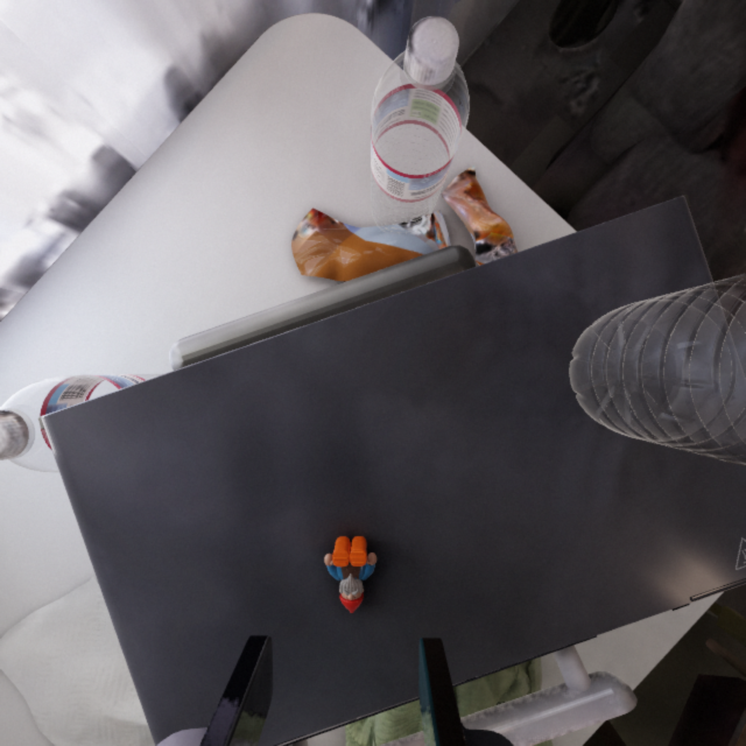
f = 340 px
Q: Q: in the gripper frame, how should the end effector translate to align with the orange snack bag located at (463, 198)? Use a full sentence.
A: Relative to where the gripper currently aims, the orange snack bag located at (463, 198) lies 4.0 in to the right and 10.7 in up.
Q: Determine the lateral and vertical displacement of the end effector required to align it with the water bottle located at (423, 153) in the gripper's frame. Use a full sentence.
A: The end effector points straight at the water bottle located at (423, 153) after shifting 1.6 in to the right and 9.3 in up.
Q: How far off is the water bottle located at (423, 153) from whoever took this picture? Use a full sentence.
A: Looking through the camera, the water bottle located at (423, 153) is about 8.6 in away.
